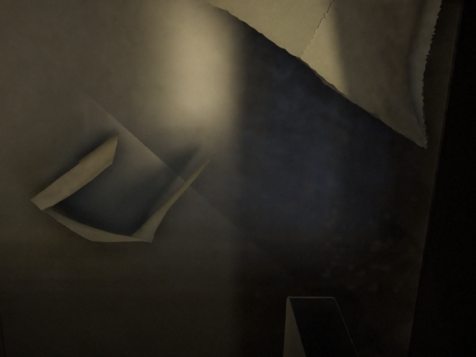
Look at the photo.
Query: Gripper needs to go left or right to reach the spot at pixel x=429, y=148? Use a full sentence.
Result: Measured against the claw, the spot at pixel x=429, y=148 lies right.
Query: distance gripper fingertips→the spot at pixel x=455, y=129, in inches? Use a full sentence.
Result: The spot at pixel x=455, y=129 is located 8.7 inches from the end effector's fingertips.
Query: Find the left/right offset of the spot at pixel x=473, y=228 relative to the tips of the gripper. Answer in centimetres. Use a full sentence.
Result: The TCP must translate sideways to align with the spot at pixel x=473, y=228, by 12.6 centimetres to the right.
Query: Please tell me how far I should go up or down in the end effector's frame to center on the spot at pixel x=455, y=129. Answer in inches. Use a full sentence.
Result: The up/down offset of the spot at pixel x=455, y=129 from the tool axis, in the gripper's own frame, is 0.6 inches down.
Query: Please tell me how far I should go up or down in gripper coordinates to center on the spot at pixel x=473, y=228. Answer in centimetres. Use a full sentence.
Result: In the gripper's frame, the vertical correction needed to align with the spot at pixel x=473, y=228 is 5.0 centimetres down.
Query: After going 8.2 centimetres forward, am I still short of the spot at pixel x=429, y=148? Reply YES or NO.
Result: YES
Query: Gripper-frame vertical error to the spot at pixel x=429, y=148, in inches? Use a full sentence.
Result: The up/down offset of the spot at pixel x=429, y=148 from the tool axis, in the gripper frame, is 1.1 inches down.
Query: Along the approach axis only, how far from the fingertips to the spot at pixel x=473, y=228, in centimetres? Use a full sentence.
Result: In the gripper's forward direction, the gap from the tips to the spot at pixel x=473, y=228 measures 15.0 centimetres.
